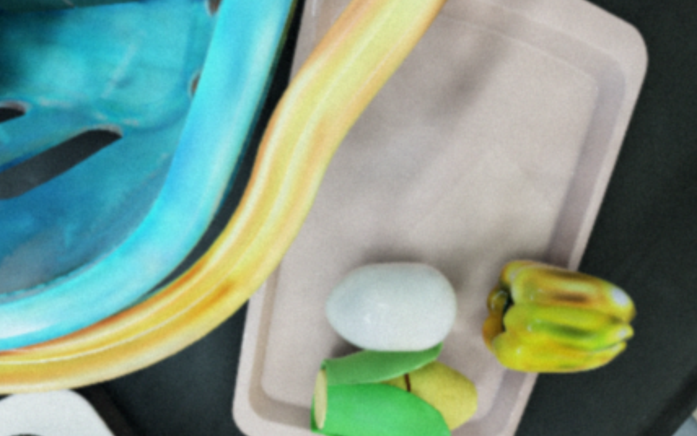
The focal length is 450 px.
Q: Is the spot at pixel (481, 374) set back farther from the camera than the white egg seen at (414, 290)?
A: Yes.
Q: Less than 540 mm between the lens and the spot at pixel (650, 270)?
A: Yes.
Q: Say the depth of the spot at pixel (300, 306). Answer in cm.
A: 20.7 cm.
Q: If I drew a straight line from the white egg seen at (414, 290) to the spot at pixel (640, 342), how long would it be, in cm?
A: 16.0 cm.
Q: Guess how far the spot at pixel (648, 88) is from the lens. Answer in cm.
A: 22.2 cm.
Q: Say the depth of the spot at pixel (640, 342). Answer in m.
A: 0.246 m.
